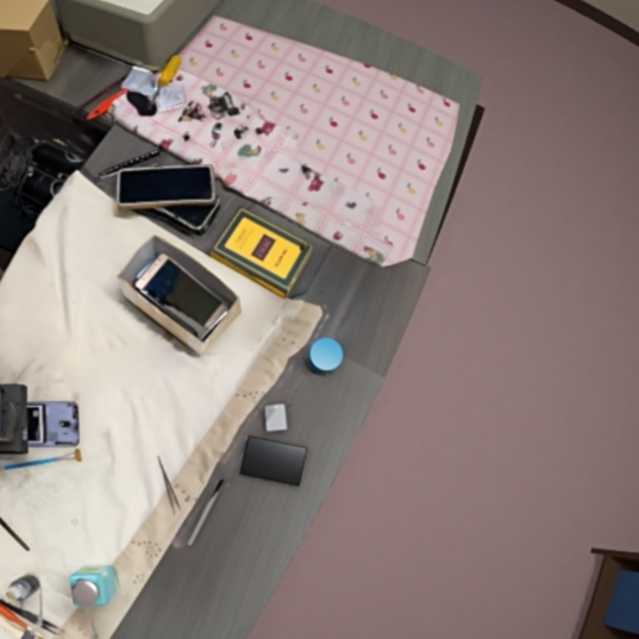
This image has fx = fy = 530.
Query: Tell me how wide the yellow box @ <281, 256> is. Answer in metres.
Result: 0.108
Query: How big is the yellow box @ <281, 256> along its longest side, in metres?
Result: 0.154
